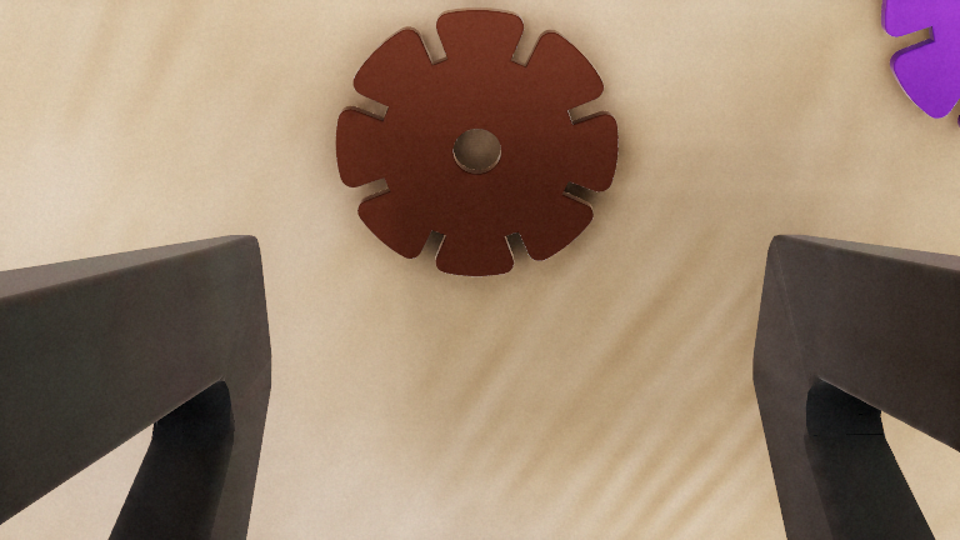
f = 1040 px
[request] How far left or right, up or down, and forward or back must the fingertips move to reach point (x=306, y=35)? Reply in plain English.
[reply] 0.9 inches to the left, 0.6 inches up and 1.4 inches forward.
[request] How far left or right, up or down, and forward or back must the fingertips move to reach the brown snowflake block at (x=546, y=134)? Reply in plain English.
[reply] 0.2 inches to the right, 0.1 inches up and 1.3 inches forward.
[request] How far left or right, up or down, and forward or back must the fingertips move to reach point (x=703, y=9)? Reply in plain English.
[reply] 0.9 inches to the right, 0.7 inches up and 1.4 inches forward.
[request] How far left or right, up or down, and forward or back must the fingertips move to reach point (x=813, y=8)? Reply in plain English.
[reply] 1.4 inches to the right, 0.7 inches up and 1.4 inches forward.
